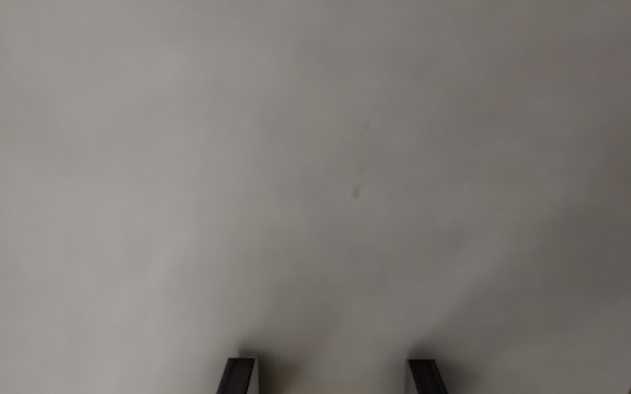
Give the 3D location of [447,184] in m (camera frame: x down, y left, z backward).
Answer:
(-0.003, -0.032, -0.084)

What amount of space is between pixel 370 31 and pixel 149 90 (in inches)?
2.03

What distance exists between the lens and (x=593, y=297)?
3.62 inches

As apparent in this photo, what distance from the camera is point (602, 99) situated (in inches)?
3.07

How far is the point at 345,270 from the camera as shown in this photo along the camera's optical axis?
9.1 centimetres

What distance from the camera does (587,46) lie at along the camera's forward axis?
0.075 meters

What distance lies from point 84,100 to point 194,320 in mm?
61

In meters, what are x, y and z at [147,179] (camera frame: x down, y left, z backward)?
(-0.005, 0.041, -0.086)

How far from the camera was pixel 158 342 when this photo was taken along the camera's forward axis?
99mm

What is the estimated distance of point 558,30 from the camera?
0.243ft

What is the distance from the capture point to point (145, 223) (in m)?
0.089

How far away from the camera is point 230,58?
0.254 ft

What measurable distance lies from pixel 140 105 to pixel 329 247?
0.056 m

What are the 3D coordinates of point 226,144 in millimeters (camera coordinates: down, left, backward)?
(-13, 21, -83)

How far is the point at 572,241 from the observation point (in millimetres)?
88

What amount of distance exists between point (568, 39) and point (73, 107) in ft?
0.367

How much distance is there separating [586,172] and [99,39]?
116 millimetres

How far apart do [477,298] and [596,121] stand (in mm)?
50
